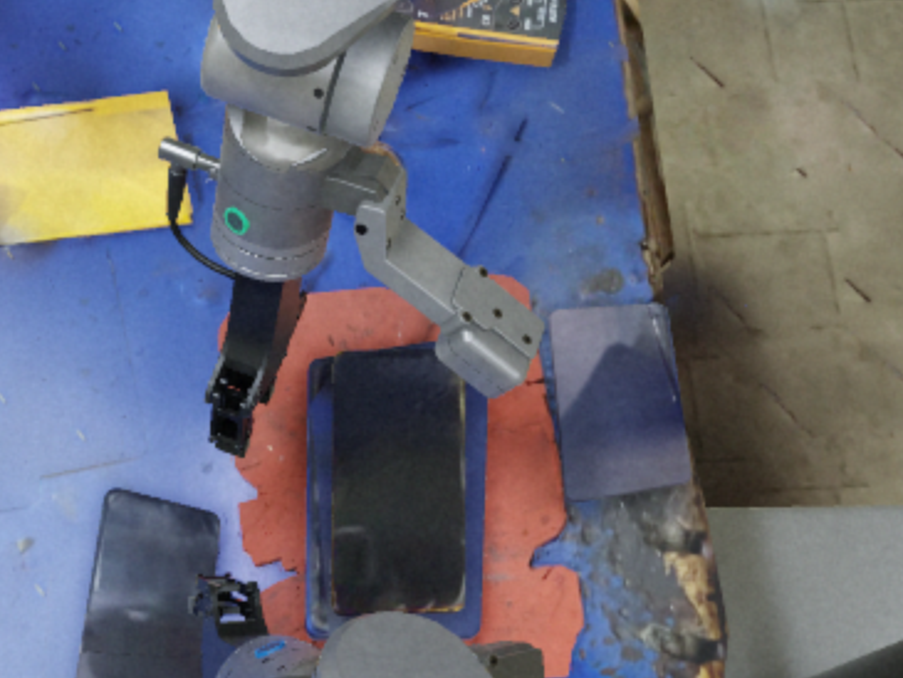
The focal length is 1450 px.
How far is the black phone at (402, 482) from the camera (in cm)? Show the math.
True span: about 7.8 cm
Edges: (331, 482), (464, 482)
Span in the image = 464 - 331 = 133 px
Distance from the camera = focal length * true span / span in the image = 1450 * 7.8 / 133 = 85.0 cm
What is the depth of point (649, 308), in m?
0.904
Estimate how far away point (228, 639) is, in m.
0.681
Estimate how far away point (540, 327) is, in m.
0.700
